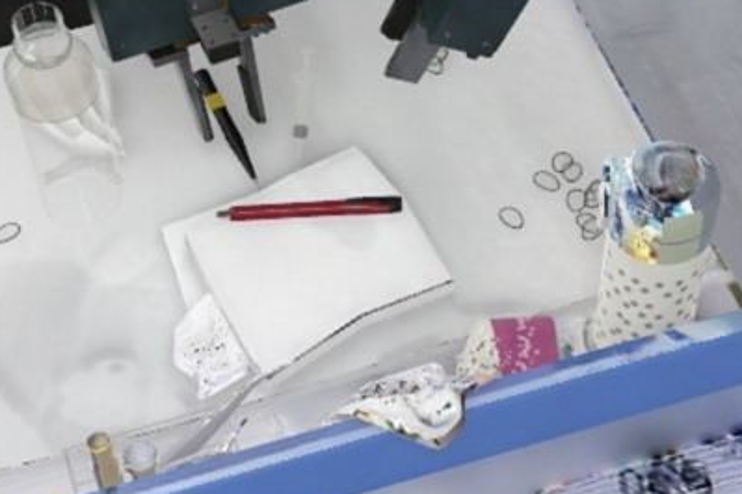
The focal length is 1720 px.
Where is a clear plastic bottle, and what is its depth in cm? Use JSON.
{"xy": [79, 125], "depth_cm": 117.1}
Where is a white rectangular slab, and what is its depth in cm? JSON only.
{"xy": [287, 316], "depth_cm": 116.3}
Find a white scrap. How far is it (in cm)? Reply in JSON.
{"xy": [214, 355], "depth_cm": 115.2}
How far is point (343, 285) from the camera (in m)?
1.176
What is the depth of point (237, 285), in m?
1.181
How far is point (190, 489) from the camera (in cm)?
104.5
